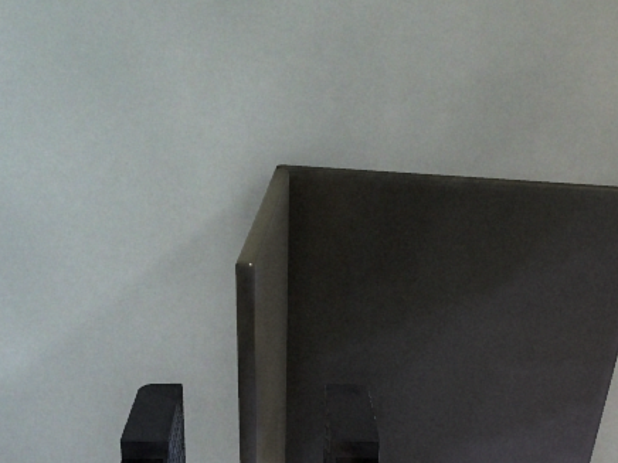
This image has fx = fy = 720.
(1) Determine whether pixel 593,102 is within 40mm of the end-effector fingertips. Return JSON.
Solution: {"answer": false}
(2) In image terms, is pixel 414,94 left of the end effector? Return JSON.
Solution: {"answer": false}
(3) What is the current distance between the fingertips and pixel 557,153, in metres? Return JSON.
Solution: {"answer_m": 0.075}
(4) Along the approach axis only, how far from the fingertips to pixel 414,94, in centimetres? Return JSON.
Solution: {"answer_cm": 1.5}
